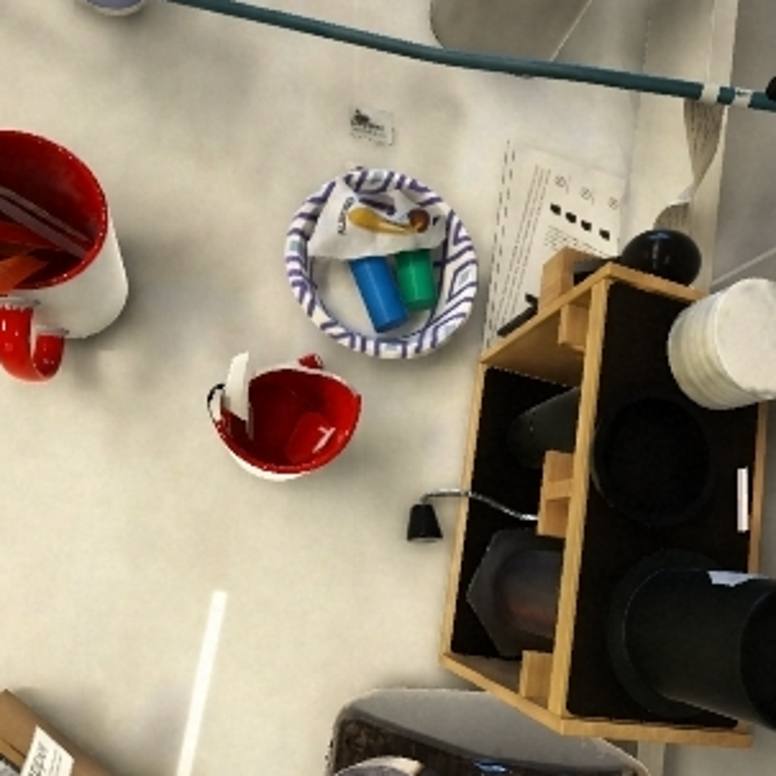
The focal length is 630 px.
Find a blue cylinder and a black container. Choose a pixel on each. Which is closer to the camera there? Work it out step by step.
Blue cylinder: pixel (382, 318), depth ≈ 48.8 cm
Black container: pixel (764, 667), depth ≈ 28.5 cm
Comparison: 28.5 < 48.8
Closer to the camera: black container
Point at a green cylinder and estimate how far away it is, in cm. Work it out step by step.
Position in the image: (421, 293)
Edges: (411, 251), (422, 312)
Span in the image = √((422 - 411)² + (312 - 251)²) = 62 px
Real span ≈ 4.7 cm
Distance = focal length × real span / span in the image = 630 × 4.7 / 62 = 47.8 cm
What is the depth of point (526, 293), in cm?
55.9
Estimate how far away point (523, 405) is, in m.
0.537
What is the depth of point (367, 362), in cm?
51.0
